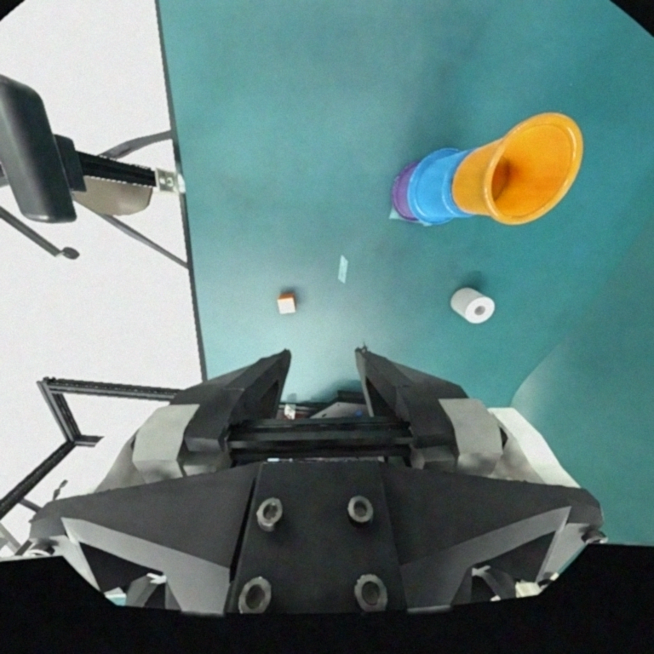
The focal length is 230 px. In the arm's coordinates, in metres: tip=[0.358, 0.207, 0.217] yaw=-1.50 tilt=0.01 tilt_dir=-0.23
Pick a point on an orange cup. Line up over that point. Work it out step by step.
Orange cup: at (489, 183)
Where the gripper would land: (322, 270)
Error right in the picture: about 0.112 m
Error up in the picture: about 0.104 m
Picture right, in the arm's axes = (cos(yaw), sin(yaw)) = (cos(-1.50), sin(-1.50)) = (0.071, -0.997)
Picture up, in the arm's axes = (-sin(yaw), cos(yaw)) = (0.997, 0.071)
Move = error right * picture right + error up * picture up = 0.112 * (0.071, -0.997) + 0.104 * (0.997, 0.071) = (0.112, -0.104) m
Target = tip + move = (0.358, 0.207) + (0.112, -0.104) = (0.470, 0.103) m
Distance to move = sqrt(0.112^2 + (-0.104)^2) = 0.153 m
Lined up to begin with (within 0.02 m)? 0.153 >= 0.02, so no
